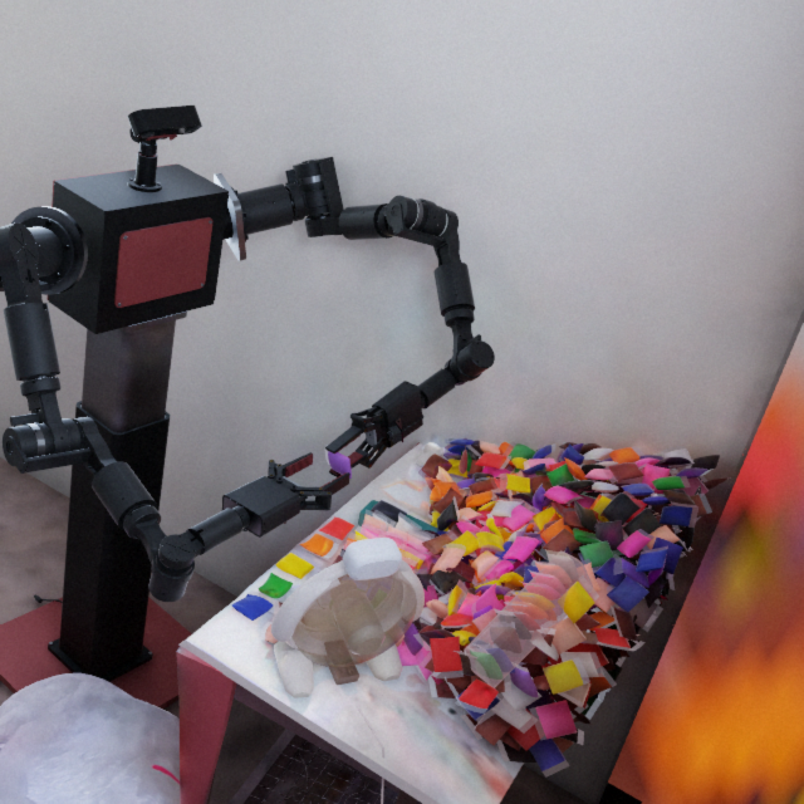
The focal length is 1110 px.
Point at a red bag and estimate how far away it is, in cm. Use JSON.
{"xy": [478, 694], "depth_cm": 180.1}
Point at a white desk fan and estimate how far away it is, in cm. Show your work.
Pixel: (327, 611)
Edges: (271, 631), (424, 600)
Apparent size = sqrt((424 - 271)**2 + (631 - 600)**2) = 156 px
Actual size ~ 26.9 cm
Depth = focal length * actual size / apparent size = 1110 * 26.9 / 156 = 191.4 cm
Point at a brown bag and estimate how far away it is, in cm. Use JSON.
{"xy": [493, 729], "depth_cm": 182.6}
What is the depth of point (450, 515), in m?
2.281
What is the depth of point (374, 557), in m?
1.767
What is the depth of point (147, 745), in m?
2.271
